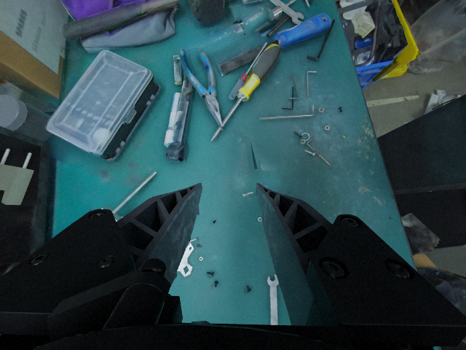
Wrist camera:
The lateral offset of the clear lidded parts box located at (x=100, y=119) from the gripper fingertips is 0.194m to the left.
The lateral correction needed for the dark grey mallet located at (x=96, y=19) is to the left.
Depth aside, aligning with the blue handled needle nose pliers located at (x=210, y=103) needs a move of 0.036m to the left and 0.060m up.
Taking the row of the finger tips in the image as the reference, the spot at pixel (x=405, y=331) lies below it.
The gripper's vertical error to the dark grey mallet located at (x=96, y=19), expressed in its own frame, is 0.196m up.
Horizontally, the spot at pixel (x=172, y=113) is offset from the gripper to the left.
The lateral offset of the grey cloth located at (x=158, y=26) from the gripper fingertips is 0.139m to the left.
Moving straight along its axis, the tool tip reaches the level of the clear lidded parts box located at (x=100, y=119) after 0.166m.
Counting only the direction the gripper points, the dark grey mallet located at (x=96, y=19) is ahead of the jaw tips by 0.282m.
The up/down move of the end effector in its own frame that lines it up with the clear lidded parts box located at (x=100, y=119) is 0.037m up.
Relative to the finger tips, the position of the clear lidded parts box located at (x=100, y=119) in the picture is higher.
